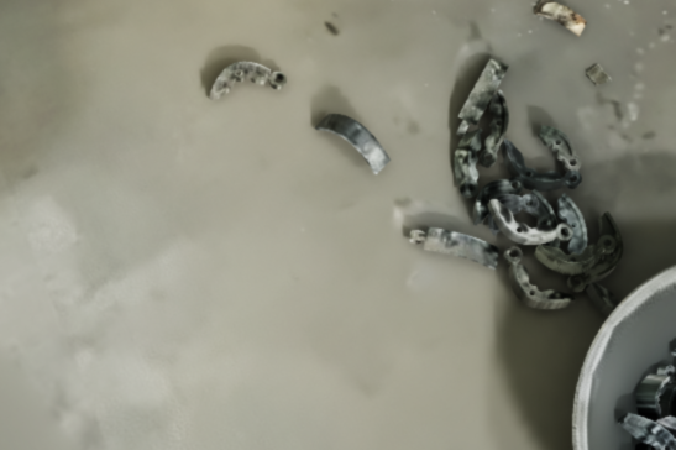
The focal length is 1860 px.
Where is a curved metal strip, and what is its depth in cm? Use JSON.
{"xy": [450, 246], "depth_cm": 176.2}
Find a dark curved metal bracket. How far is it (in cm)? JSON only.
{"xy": [592, 289], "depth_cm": 175.7}
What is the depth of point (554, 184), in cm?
179.5
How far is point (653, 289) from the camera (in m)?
1.671
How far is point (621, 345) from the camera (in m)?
1.678
